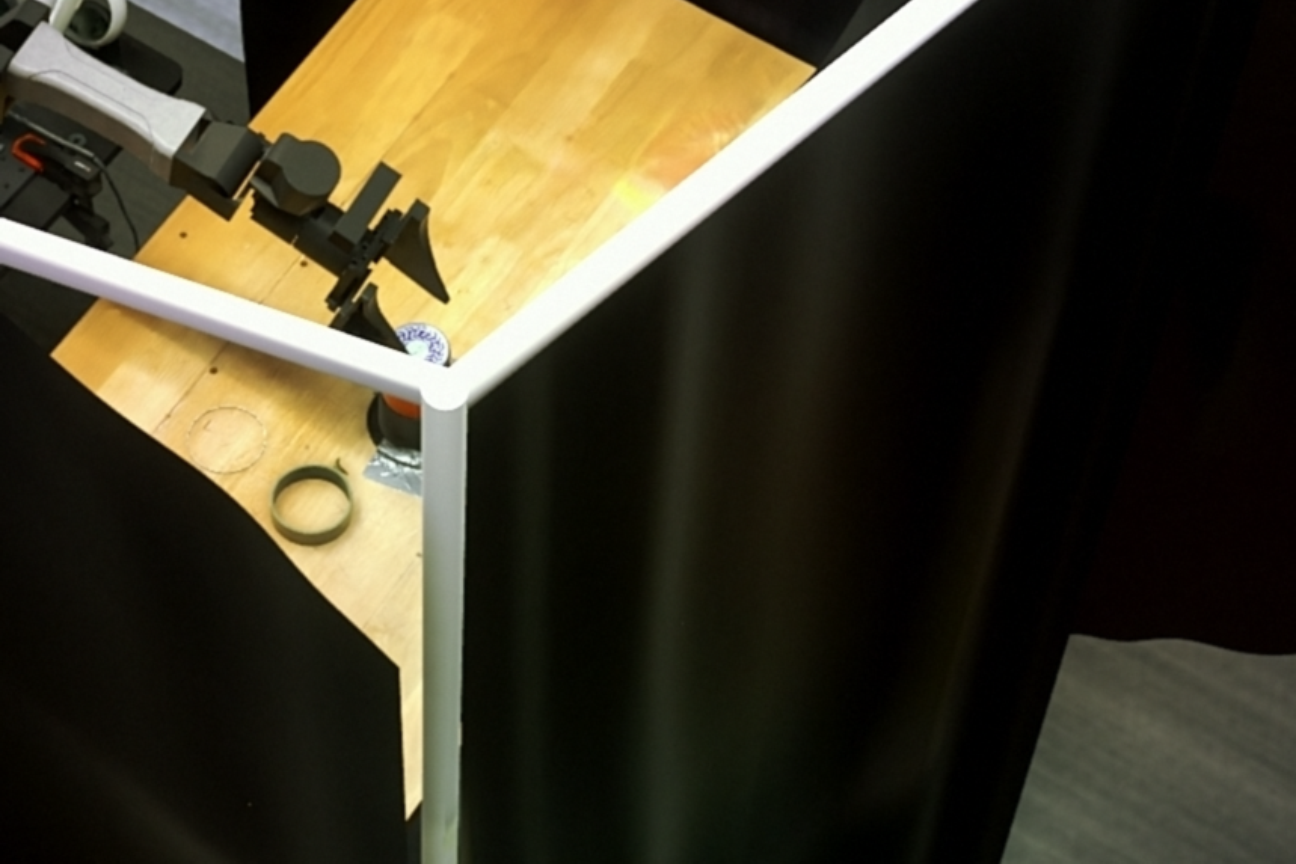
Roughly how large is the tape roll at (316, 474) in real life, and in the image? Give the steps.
Physical size: about 8.4 cm
Opposite edges: (270, 514), (352, 495)
Size in the image = sqrt((352 - 270)^2 + (514 - 495)^2) = 84 px
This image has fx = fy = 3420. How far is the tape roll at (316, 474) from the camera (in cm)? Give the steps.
Distance = focal length * physical size / size in the image = 3420 * 8.4 / 84 = 342.0 cm
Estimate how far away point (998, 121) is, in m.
2.551
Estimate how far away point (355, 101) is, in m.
3.700
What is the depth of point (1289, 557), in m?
4.179
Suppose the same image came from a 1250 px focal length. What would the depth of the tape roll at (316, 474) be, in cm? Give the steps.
Distance = focal length * physical size / size in the image = 1250 * 8.4 / 84 = 125.0 cm
